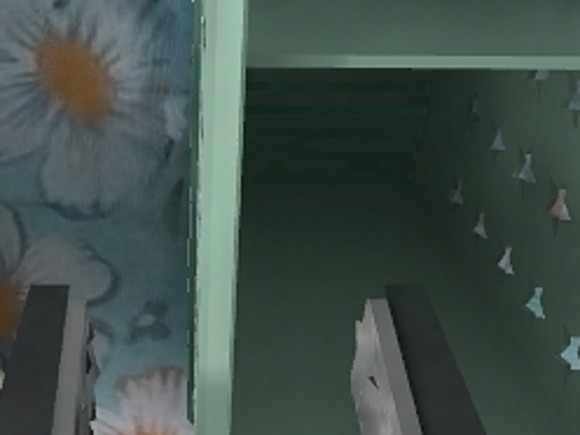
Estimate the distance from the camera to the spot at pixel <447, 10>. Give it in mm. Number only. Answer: 135
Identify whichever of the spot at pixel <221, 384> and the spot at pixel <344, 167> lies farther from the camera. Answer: spot at pixel <344, 167>
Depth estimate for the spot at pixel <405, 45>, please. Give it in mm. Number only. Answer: 116
